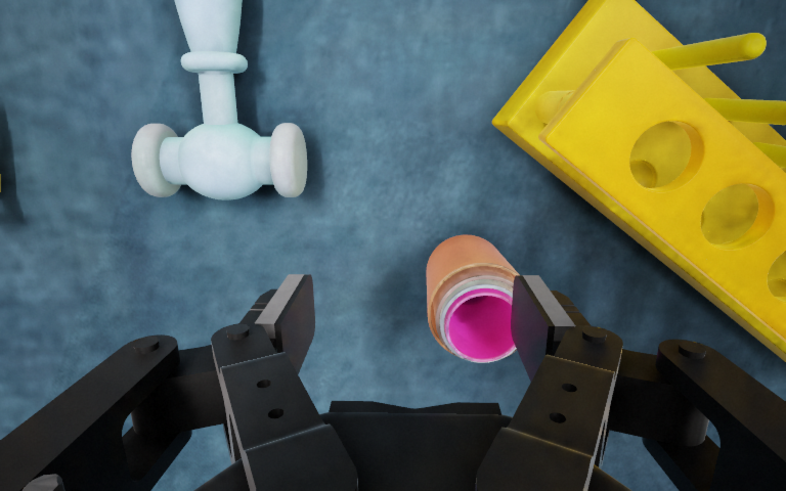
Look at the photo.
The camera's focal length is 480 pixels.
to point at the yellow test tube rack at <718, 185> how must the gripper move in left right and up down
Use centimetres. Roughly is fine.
In the plane perpendicular to the gripper's axis, the tool must move to align with the yellow test tube rack by 10 cm right and 4 cm up.
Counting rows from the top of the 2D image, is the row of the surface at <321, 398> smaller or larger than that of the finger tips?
The row number is larger for the surface at <321, 398>.
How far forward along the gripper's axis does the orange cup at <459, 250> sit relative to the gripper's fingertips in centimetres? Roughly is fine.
The along-axis distance from the fingertips to the orange cup at <459, 250> works out to 7 cm.
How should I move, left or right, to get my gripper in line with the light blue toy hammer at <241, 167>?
Compared with the jaws, the light blue toy hammer is off to the left.
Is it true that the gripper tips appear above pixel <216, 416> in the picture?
Yes.
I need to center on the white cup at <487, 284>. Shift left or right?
The lateral correction needed for the white cup at <487, 284> is to the right.
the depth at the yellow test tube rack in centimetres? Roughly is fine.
The yellow test tube rack appears at a camera distance of 15 cm.
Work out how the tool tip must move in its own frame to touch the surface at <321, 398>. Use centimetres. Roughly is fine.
The three-part move needed to put the fingertips on the surface at <321, 398> is 5 cm left, 11 cm down and 10 cm forward.
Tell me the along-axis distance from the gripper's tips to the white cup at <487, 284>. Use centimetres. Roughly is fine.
Counting only the direction the gripper points, the white cup at <487, 284> is ahead of the jaw tips by 4 cm.
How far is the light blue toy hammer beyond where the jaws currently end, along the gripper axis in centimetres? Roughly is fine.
The gripper's remaining advance to be level with the light blue toy hammer is 7 cm.
